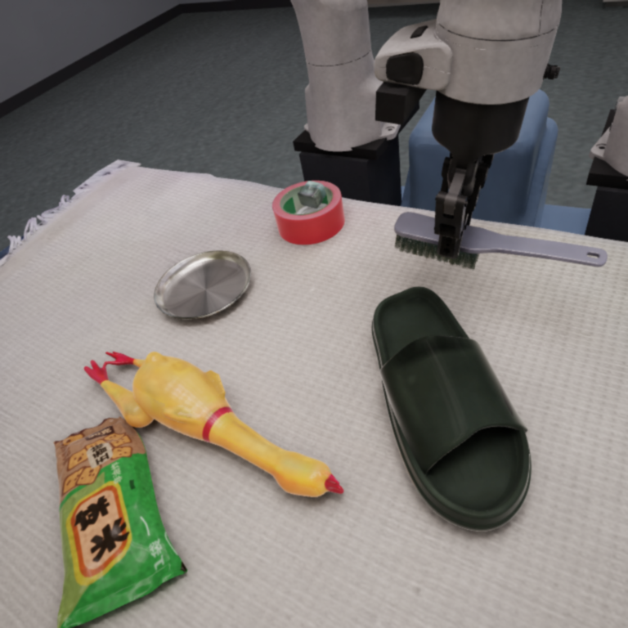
the yellow rubber chicken located at (163, 392) observed depth:
49 cm
the dark green slipper located at (448, 421) depth:
41 cm
camera depth of the grey brush located at (417, 231):
53 cm
